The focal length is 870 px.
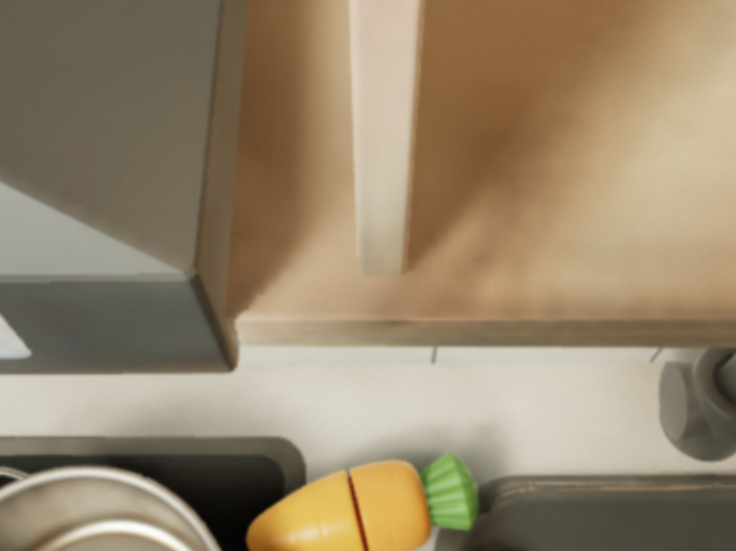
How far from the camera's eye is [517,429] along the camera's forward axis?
0.386 meters

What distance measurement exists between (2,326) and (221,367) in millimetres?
31

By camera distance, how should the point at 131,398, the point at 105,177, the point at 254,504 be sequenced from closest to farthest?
the point at 105,177
the point at 254,504
the point at 131,398

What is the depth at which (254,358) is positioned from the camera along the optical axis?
1.289 ft

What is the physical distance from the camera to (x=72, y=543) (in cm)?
35.9

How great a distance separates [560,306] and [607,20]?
0.054 m

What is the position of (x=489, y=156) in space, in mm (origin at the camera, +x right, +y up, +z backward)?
(18, 18, -130)

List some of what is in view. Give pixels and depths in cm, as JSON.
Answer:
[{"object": "carrot", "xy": [331, 530], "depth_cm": 33.2}]

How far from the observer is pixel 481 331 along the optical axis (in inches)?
4.74

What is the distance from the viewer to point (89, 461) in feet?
1.233

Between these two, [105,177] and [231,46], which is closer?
[105,177]

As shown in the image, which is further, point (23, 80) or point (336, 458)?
point (336, 458)

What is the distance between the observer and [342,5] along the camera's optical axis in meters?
0.145

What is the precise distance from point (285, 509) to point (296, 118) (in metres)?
0.238

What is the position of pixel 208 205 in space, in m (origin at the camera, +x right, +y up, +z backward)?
(-0.020, 0.009, -0.108)

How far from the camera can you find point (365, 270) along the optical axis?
119 millimetres

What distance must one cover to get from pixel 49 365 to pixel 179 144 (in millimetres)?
40

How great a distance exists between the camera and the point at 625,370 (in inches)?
15.71
